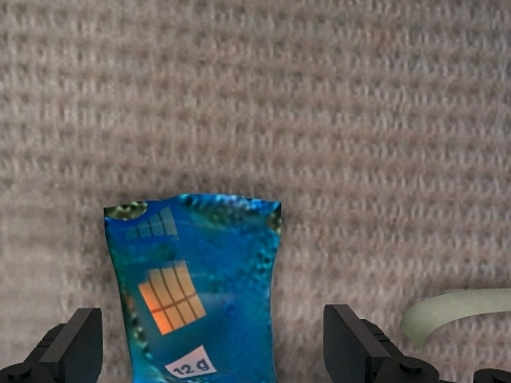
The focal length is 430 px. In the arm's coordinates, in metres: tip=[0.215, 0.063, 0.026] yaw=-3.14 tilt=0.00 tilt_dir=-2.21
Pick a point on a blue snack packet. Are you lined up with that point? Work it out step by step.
Blue snack packet: pixel (186, 241)
Going straight down, the gripper lands at: (212, 323)
Gap right in the picture ≈ -0.009 m
Gap up in the picture ≈ 0.028 m
Picture right, in the arm's axes = (cos(yaw), sin(yaw)) = (cos(-3.14), sin(-3.14)) = (-1.000, -0.002)
Picture up, in the arm's axes = (-sin(yaw), cos(yaw)) = (0.002, -1.000)
Move = gap right × picture right + gap up × picture up = -0.009 × (-1.000, -0.002) + 0.028 × (0.002, -1.000) = (0.009, -0.028) m
Target = tip + move = (0.215, 0.063) + (0.009, -0.028) = (0.224, 0.035) m
Distance to move = √(0.009² + (-0.028)²) = 0.029 m
Lined up (within 0.02 m)? 0.029 ≥ 0.02, so no
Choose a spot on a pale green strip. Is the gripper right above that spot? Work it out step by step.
Pale green strip: pixel (422, 327)
Going straight down, the gripper lands at: (212, 323)
Gap right in the picture ≈ 0.078 m
Gap up in the picture ≈ -0.004 m
Picture right, in the arm's axes = (cos(yaw), sin(yaw)) = (cos(-3.14), sin(-3.14)) = (-1.000, -0.002)
Picture up, in the arm's axes = (-sin(yaw), cos(yaw)) = (0.002, -1.000)
Move = gap right × picture right + gap up × picture up = 0.078 × (-1.000, -0.002) + (-0.004) × (0.002, -1.000) = (-0.078, 0.004) m
Target = tip + move = (0.215, 0.063) + (-0.078, 0.004) = (0.137, 0.067) m
Distance to move = √((-0.078)² + 0.004²) = 0.078 m
Lined up (within 0.02 m)? 0.078 ≥ 0.02, so no
